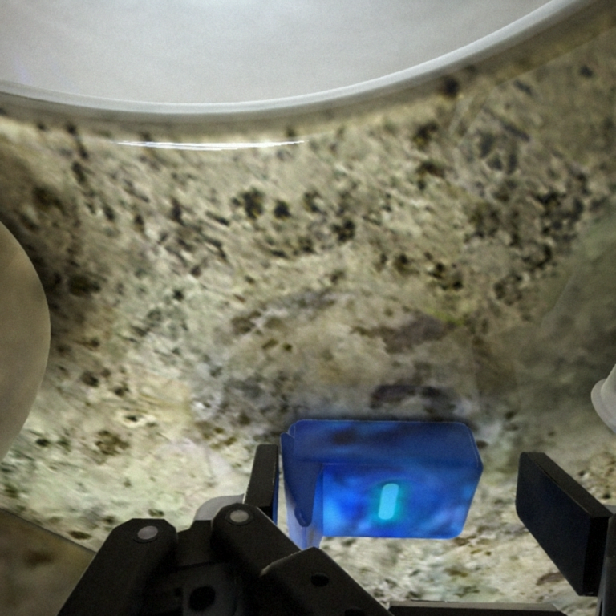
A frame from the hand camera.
Should the TCP slide left or right to align with the point at (119, 63)?
Answer: left
How far away does the point at (119, 63) sit from the point where this was shot? [millimeters] Digits only.
Answer: 177
How long is a straight line from the fingertips to the point at (122, 438)? [millimeters] Digits only.
Answer: 93
how far left-right is the point at (507, 522) relative to the hand
[millimeters] Digits only. Use signs: + is left.
Answer: -50
Along the gripper frame's vertical axis, how far is the point at (507, 522) from where the gripper points? [millimeters] Digits only. Use signs: + is down.
Answer: +36
What distance is the point at (507, 522) from the camera at? [millimeters] Digits only.
Answer: 186
In the tool frame, what's the up-or-down component of the offset to the point at (119, 63) from the tool axis? [millimeters] Digits only. Positive means down.
Answer: -139
